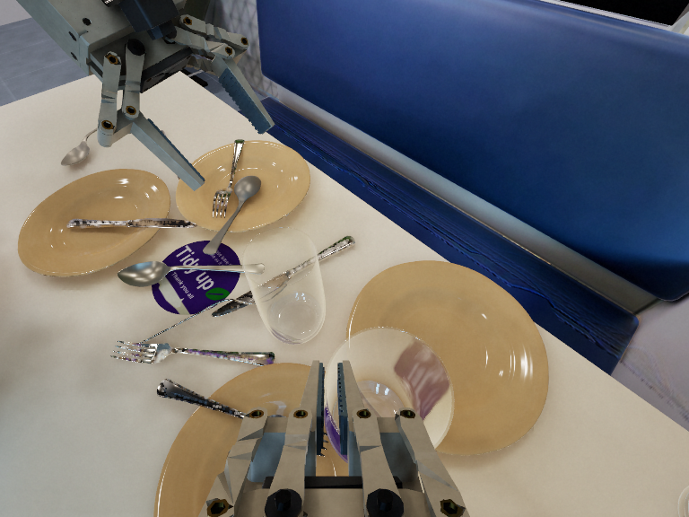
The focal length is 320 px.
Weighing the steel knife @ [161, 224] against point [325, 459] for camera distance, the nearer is point [325, 459].
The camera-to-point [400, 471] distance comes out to 13 cm.
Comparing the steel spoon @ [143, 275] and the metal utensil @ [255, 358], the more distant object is the steel spoon.
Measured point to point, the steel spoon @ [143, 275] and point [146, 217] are 10 cm apart.
